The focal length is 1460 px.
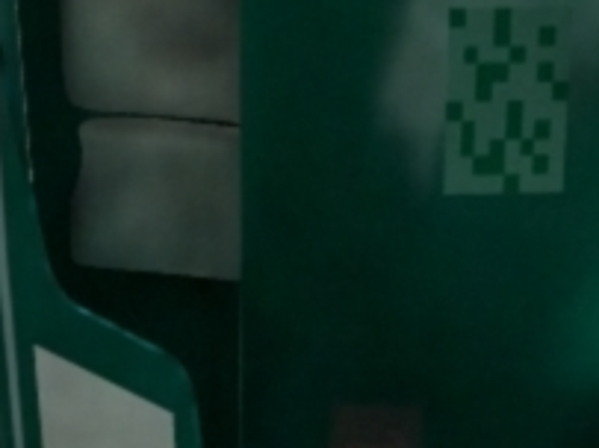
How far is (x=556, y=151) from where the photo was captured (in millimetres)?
116

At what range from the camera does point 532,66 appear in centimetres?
11.4

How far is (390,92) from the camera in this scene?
4.49 inches

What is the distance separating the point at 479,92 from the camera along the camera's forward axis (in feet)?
0.374

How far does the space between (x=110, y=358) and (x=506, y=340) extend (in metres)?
0.037

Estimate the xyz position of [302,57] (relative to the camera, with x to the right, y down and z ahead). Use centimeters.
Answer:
(0.0, -1.3, 11.3)

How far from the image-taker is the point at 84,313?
0.099m

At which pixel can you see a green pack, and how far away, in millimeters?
(249, 313), 119 millimeters

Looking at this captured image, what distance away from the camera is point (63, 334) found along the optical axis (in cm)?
10.1

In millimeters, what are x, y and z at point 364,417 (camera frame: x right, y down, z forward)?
(5, 16, 121)

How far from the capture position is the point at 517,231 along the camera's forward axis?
11.8 centimetres

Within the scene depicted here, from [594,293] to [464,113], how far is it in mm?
19

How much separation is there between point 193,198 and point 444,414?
0.091 feet

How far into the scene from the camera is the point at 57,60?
12.3 centimetres
